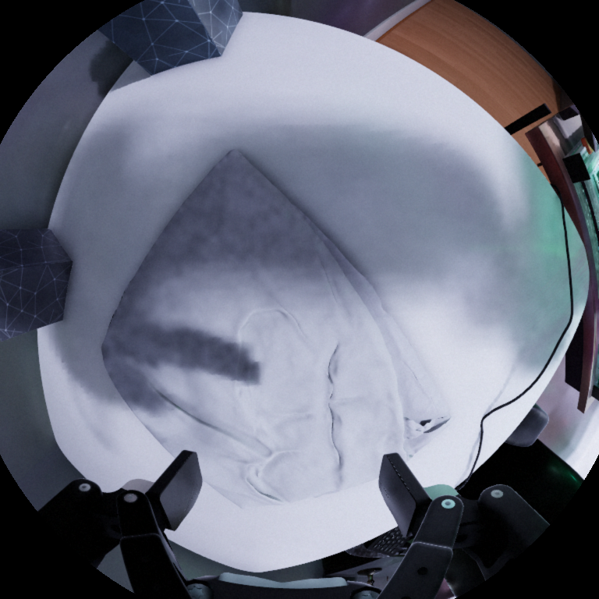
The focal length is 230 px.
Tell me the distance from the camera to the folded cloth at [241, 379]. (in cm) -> 18.6 cm.
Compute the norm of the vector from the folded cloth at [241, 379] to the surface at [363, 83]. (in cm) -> 30.2 cm.
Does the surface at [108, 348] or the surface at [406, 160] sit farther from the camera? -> The surface at [108, 348].
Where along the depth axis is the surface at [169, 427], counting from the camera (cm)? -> 21.0 cm.
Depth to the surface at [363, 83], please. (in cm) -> 15.0 cm.
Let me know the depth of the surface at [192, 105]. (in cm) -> 16.6 cm.
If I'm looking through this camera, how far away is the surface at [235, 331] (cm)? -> 17.6 cm.
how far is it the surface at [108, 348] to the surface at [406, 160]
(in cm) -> 36.5 cm.
